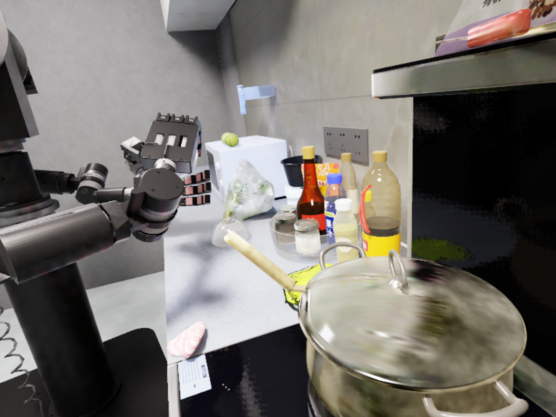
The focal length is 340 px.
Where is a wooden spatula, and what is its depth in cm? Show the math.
Pixel: (282, 280)
Endpoints: (225, 235), (301, 292)
Size in the image = √((301 − 225)² + (292 − 235)²) = 95 px
Real size ≈ 13.0 cm
Depth = focal length × real size ÷ size in the image = 340 × 13.0 ÷ 95 = 46.5 cm
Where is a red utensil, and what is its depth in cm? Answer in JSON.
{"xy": [520, 19], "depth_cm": 26.5}
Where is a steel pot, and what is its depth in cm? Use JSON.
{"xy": [471, 402], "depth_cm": 31.1}
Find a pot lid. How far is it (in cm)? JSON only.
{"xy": [416, 332], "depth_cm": 33.2}
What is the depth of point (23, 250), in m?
0.428
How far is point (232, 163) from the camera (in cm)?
136.6
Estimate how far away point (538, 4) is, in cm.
38.0
